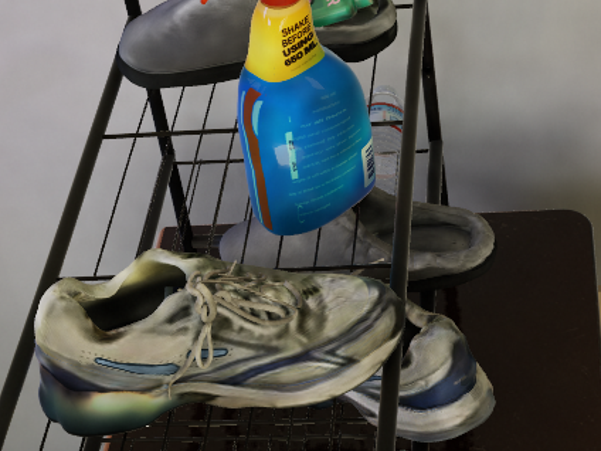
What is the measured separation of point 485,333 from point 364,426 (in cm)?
17.0

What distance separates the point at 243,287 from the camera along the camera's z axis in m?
1.120

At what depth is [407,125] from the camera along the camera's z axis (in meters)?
1.370

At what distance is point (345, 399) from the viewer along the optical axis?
1.348 metres

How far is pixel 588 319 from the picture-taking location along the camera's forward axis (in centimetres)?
161.2

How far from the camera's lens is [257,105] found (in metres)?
1.225

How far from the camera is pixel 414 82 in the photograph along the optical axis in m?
1.417

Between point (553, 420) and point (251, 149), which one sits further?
point (553, 420)

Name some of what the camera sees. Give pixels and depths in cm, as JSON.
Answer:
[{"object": "sneaker", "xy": [308, 346], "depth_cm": 112.5}, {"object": "blue spray bottle", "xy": [299, 87], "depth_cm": 121.3}, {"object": "black shoe rack", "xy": [51, 277], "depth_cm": 128.1}]

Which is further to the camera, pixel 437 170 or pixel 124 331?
pixel 437 170

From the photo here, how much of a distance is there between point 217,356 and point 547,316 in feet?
1.956

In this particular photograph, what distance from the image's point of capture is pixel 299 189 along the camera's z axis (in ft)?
4.123

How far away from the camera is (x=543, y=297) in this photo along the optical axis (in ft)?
5.404

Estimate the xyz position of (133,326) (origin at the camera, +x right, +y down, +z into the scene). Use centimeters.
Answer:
(-11.6, 7.0, 109.9)

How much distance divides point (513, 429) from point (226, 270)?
48.5 centimetres

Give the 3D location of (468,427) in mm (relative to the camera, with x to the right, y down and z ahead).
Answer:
(137, 165, 1295)

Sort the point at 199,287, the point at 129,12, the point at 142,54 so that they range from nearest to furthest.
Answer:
the point at 199,287
the point at 142,54
the point at 129,12
